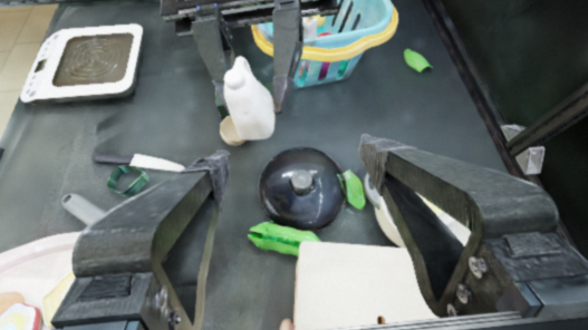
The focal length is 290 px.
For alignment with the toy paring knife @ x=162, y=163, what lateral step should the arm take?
Left: 0.161 m
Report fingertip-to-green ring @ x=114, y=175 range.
0.346 m
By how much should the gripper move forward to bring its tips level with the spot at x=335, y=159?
0.204 m
